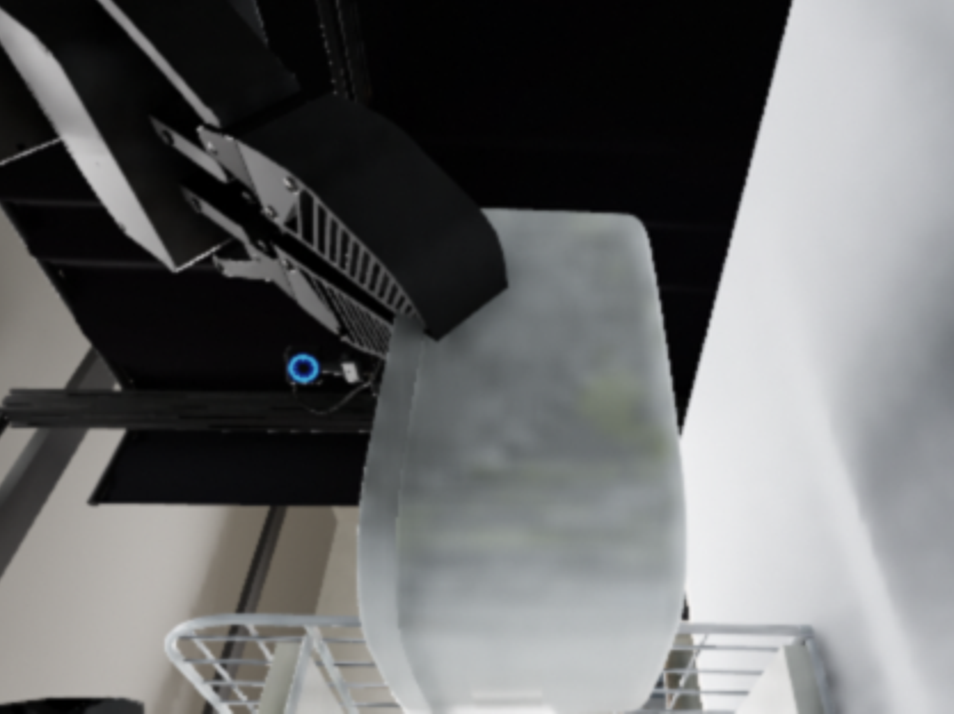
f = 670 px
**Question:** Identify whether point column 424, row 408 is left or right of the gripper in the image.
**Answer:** left

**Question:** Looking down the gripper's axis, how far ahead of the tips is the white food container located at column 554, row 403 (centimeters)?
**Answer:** 4.6 centimeters

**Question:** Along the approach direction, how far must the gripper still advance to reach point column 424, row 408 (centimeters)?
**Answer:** 4.5 centimeters

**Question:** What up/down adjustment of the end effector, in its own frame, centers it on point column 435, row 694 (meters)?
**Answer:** 0.041 meters down

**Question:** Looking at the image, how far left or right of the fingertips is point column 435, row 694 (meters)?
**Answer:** 0.026 meters to the left

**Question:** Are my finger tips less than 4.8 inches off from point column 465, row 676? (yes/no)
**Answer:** yes

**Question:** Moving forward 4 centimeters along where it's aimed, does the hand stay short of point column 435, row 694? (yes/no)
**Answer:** yes

